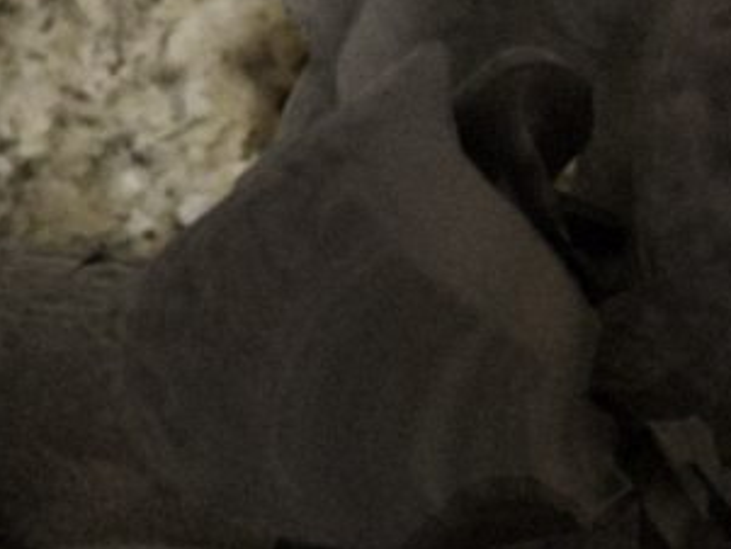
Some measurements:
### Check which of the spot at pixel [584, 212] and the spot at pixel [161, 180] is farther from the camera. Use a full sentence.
Of the spot at pixel [584, 212] and the spot at pixel [161, 180], the one sitting further away is the spot at pixel [161, 180].

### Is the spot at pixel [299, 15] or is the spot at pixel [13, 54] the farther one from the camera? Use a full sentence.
In this photo, of the spot at pixel [299, 15] and the spot at pixel [13, 54], the more distant one is the spot at pixel [13, 54].

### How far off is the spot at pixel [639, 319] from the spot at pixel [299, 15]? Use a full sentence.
Measured point to point, the spot at pixel [299, 15] and the spot at pixel [639, 319] are 10.6cm apart.

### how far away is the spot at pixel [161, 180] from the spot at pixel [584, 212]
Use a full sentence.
The Euclidean distance from the spot at pixel [584, 212] to the spot at pixel [161, 180] measures 12.5cm.

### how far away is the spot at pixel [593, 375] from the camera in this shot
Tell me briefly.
The depth of the spot at pixel [593, 375] is 12.2cm.

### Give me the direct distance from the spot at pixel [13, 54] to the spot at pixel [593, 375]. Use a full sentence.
The direct distance between the spot at pixel [13, 54] and the spot at pixel [593, 375] works out to 17.8cm.

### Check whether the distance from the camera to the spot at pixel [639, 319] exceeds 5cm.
Yes.

